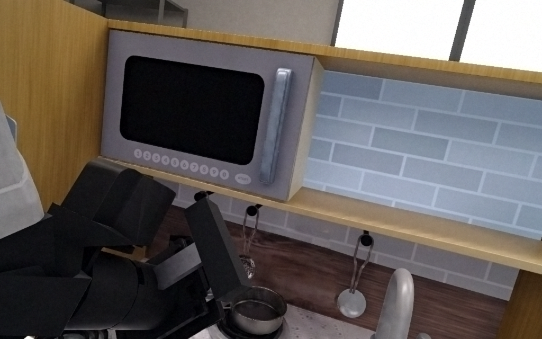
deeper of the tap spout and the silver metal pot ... The silver metal pot
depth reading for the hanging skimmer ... 58.2 centimeters
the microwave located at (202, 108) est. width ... 19.3 centimeters
